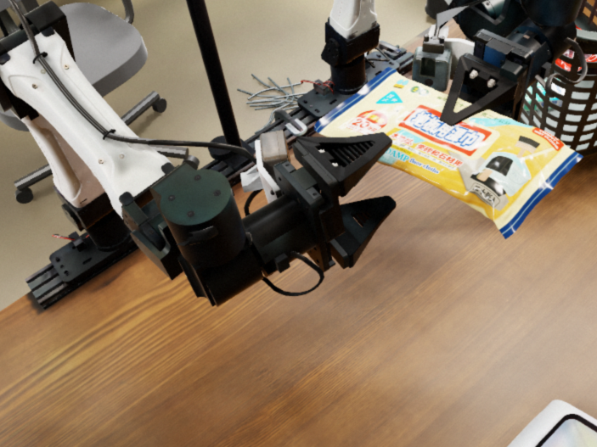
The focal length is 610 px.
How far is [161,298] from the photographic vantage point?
3.027ft

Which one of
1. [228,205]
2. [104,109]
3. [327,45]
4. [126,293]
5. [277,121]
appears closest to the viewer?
[228,205]

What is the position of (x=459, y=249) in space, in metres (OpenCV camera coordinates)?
(0.240, 0.039, 0.904)

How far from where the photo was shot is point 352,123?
2.040 ft

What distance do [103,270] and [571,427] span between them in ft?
2.28

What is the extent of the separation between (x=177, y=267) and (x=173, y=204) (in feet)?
0.36

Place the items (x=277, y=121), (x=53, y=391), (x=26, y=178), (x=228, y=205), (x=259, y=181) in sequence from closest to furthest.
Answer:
(x=228, y=205), (x=259, y=181), (x=53, y=391), (x=277, y=121), (x=26, y=178)

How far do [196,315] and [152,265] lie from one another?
4.91 inches

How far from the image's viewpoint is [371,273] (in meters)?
0.90

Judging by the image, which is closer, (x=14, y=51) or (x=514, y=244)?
(x=14, y=51)

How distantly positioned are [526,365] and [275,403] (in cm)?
32.9

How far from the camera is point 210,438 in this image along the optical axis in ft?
2.55

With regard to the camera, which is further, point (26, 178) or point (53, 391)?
point (26, 178)

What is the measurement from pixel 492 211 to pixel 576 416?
0.29 m

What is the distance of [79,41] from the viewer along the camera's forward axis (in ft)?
6.12

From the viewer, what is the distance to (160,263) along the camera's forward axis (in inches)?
21.75

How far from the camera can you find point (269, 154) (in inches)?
23.07

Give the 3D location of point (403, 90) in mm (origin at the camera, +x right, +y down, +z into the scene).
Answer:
(112, -142, 651)

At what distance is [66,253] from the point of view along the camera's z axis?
96.4cm

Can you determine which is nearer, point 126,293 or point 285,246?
point 285,246

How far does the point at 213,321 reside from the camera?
884 mm

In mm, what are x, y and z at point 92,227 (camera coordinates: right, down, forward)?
(-307, 6, 912)

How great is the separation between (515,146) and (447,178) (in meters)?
0.08
